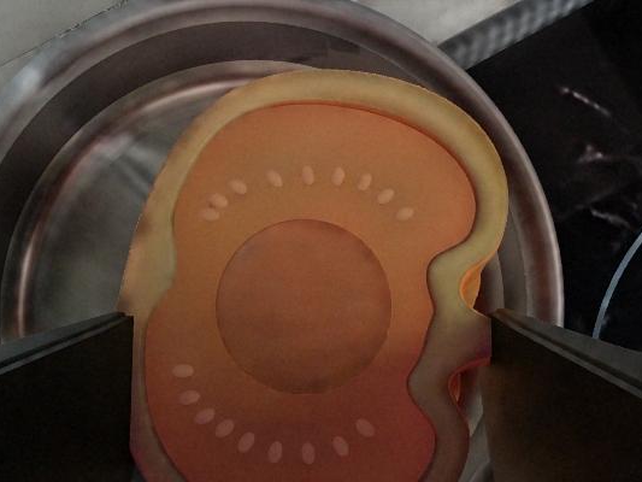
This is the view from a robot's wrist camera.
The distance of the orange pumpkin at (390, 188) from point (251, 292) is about 0.02 m.
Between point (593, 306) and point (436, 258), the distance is 0.06 m.
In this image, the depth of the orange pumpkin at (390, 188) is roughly 0.12 m.
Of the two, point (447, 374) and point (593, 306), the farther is point (593, 306).
